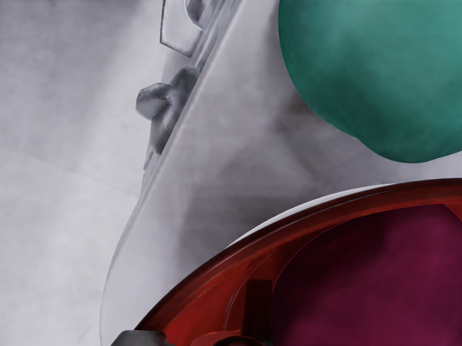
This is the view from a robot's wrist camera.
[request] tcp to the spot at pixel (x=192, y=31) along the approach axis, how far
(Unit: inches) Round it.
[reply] 5 in
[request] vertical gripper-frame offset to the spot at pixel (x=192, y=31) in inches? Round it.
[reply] 3 in up
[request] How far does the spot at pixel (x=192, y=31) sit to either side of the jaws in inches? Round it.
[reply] 3 in to the left
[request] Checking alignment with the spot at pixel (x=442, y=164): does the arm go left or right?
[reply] Right
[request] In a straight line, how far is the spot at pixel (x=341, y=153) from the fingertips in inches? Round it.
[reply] 2 in
